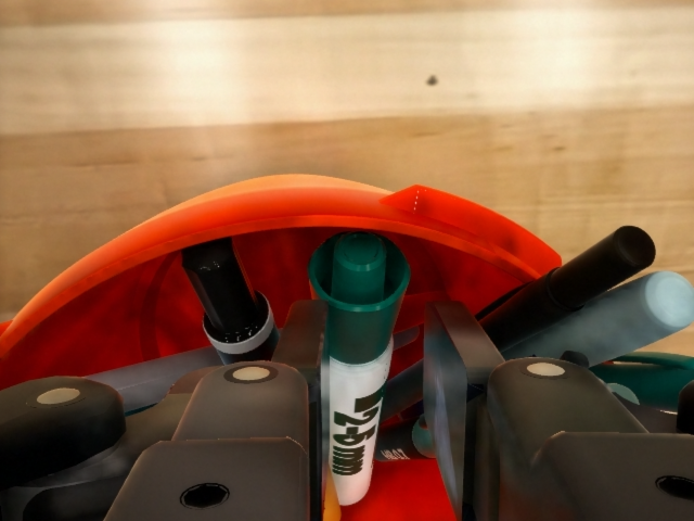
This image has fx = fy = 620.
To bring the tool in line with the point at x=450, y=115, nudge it right.
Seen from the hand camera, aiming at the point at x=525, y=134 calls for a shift up.
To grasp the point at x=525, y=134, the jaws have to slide right.
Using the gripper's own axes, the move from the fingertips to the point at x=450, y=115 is 0.9 inches right, 1.8 inches up and 2.7 inches forward.
